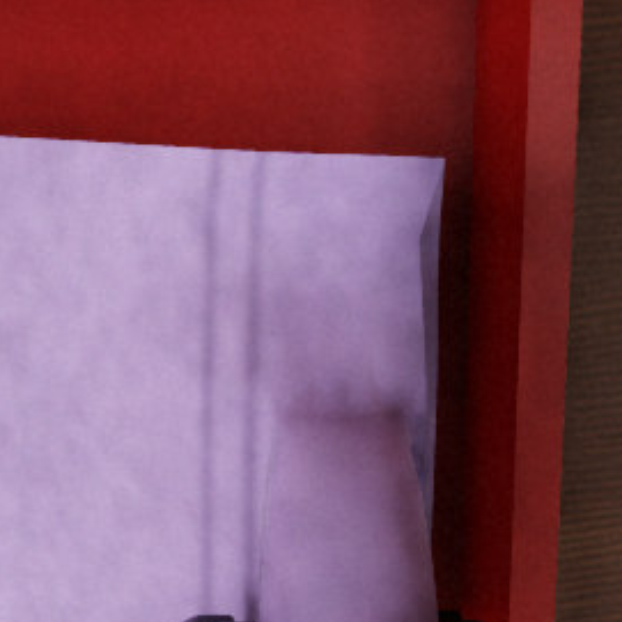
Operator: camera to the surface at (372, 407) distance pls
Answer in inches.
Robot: 3.5 in.
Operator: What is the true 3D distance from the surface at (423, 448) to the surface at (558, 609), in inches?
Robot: 6.6 in.
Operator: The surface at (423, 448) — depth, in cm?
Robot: 9.3 cm.
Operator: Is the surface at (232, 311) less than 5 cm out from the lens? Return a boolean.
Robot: False
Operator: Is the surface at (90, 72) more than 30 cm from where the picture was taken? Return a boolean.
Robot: False
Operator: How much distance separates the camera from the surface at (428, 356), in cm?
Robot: 9.4 cm.
